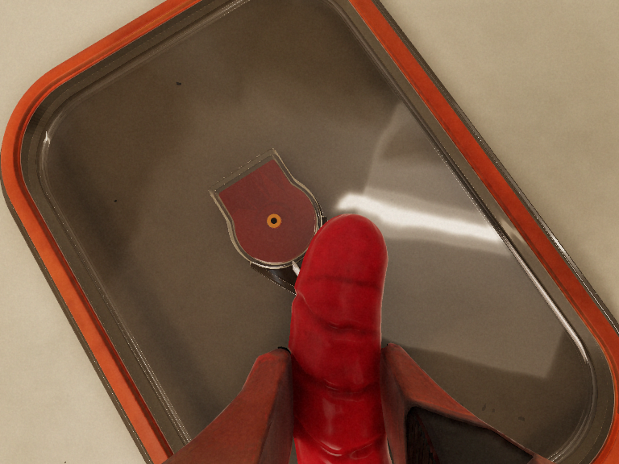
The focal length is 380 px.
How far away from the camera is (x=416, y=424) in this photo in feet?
0.254

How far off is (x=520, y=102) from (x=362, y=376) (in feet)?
0.386

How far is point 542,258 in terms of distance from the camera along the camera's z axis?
0.397 feet

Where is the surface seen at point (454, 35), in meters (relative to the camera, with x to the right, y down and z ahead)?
(0.057, -0.077, 0.149)

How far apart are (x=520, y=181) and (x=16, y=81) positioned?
7.89 inches

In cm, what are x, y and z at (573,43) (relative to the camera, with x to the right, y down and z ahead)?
(10.3, -7.3, 14.6)

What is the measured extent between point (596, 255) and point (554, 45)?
0.270 ft

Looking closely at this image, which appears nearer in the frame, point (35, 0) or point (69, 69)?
point (69, 69)

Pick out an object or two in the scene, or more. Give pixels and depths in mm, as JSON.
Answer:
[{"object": "red sausage", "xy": [330, 370], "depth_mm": 104}]

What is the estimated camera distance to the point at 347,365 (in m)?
0.105

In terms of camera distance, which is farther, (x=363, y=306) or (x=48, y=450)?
(x=48, y=450)

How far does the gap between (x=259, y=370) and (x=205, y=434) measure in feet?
0.088

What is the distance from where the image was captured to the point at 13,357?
0.142 m

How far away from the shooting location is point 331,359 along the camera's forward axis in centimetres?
10.5

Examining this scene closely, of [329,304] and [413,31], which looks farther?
[413,31]

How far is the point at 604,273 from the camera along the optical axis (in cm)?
13.5

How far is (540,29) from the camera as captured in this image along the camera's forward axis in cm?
14.7

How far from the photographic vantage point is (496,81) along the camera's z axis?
146 mm
